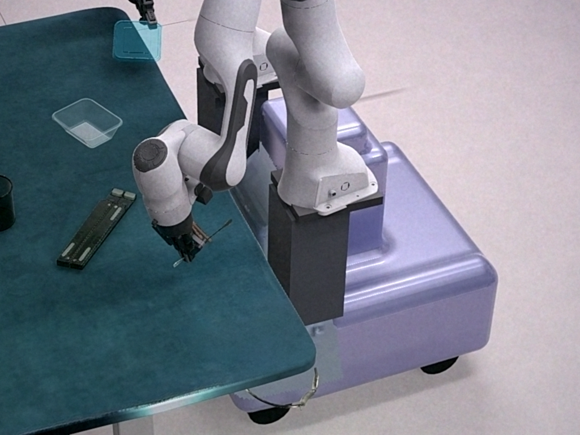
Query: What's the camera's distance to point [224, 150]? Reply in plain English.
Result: Looks like 9.3 ft.
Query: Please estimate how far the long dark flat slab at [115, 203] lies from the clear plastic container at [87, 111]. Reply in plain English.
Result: Just about 1.2 ft.
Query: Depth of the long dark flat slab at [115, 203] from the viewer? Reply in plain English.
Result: Roughly 10.9 ft.
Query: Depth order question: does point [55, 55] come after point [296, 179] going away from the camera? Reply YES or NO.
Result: YES
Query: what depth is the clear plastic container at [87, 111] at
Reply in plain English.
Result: It's about 11.7 ft away.
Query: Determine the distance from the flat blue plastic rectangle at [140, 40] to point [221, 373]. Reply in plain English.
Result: 3.5 ft
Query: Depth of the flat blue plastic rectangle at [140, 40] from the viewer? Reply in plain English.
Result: Roughly 12.1 ft from the viewpoint.
